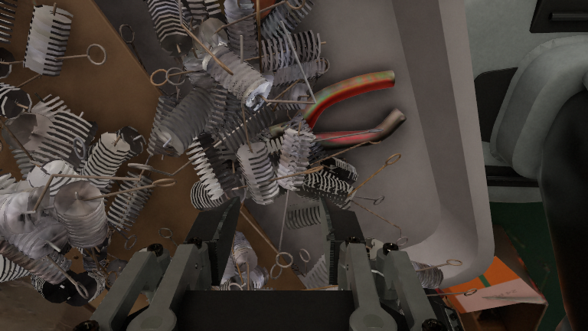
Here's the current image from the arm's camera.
(1) Range to point column 436, row 307? Use a full sentence.
Solution: The depth of point column 436, row 307 is 28.7 cm.
(2) Say the depth of point column 574, row 191. Use a full sentence.
Solution: In camera coordinates, point column 574, row 191 has a depth of 42.0 cm.
(3) How far does the camera sit from point column 334, row 149? Use a full sentence.
Solution: Measured from the camera, point column 334, row 149 is 29.1 cm away.
(4) Camera distance of point column 125, row 197? Use a full sentence.
Solution: The depth of point column 125, row 197 is 25.4 cm.
(5) Let me know the depth of point column 194, row 229. Use a full sentence.
Solution: The range from the camera to point column 194, row 229 is 14.1 cm.
(6) Looking at this photo, what's the depth of point column 404, row 249? Use a full sentence.
Solution: The range from the camera to point column 404, row 249 is 38.0 cm.
